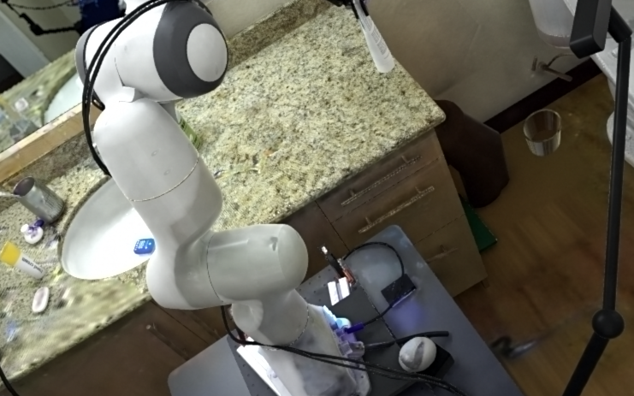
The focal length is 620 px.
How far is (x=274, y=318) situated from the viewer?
97.3 cm

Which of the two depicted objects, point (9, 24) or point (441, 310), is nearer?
point (441, 310)

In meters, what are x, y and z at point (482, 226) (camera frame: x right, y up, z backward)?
(0.567, -0.097, -2.137)

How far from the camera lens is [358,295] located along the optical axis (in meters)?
1.212

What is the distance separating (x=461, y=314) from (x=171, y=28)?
2.517 feet

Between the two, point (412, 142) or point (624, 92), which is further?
point (412, 142)

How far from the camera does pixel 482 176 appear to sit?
2.075m

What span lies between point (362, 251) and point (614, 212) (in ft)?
2.020

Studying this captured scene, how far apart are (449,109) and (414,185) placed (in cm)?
52.1

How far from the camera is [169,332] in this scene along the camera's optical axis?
152.8 cm

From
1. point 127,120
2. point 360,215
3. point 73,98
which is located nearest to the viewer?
point 127,120

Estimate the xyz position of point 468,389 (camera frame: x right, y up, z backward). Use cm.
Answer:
(26.8, -33.9, -110.1)

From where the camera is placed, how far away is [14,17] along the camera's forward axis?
4.635ft

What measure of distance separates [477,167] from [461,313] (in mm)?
940

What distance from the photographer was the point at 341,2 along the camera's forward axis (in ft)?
4.019

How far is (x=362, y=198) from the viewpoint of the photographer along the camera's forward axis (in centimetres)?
146.4

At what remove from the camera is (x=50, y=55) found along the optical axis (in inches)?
59.11
